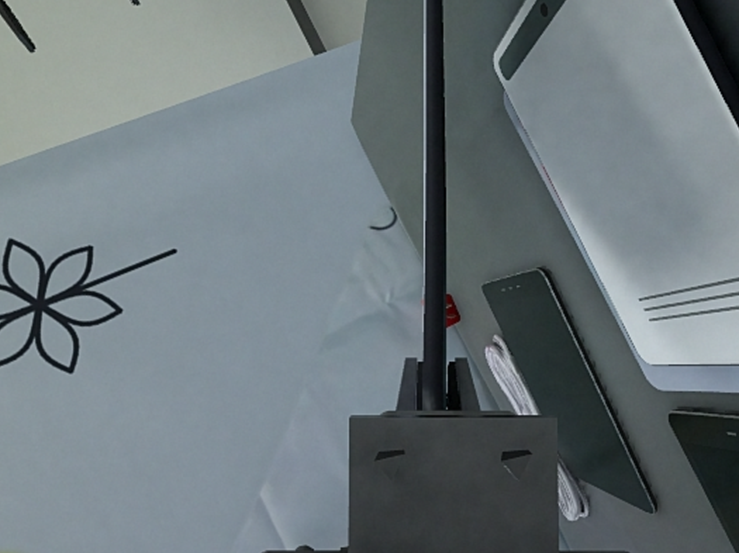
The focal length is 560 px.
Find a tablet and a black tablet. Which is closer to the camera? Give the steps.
Tablet: at (435, 104), depth ≈ 17.2 cm
Black tablet: at (558, 390), depth ≈ 46.7 cm
Depths: 17.2 < 46.7
Closer: tablet
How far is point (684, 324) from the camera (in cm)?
26.9
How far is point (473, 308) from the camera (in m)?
0.594
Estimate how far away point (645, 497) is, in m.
0.409
